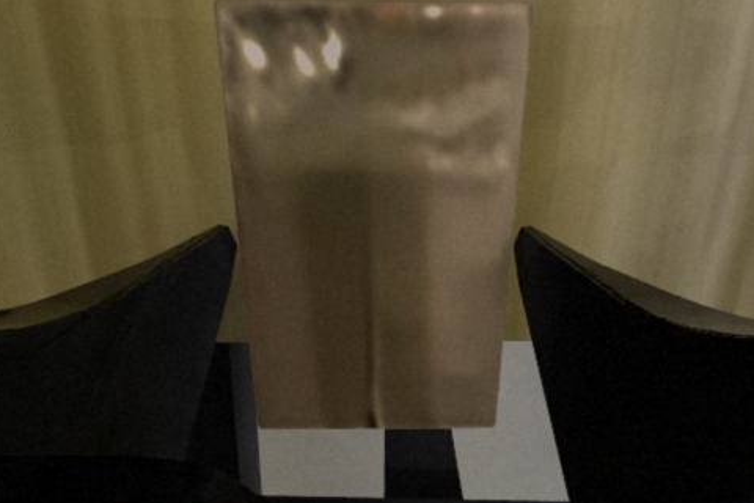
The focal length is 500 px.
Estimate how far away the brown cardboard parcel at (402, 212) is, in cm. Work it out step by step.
Real size ≈ 8.3 cm
Edge pixels: (235, 212), (514, 212)
Size in the image = 514 − 235 = 279 px
Distance from the camera = focal length × real size / size in the image = 500 × 8.3 / 279 = 14.9 cm
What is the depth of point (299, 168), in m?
0.144
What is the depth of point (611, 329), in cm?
9.3
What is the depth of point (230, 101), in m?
0.138
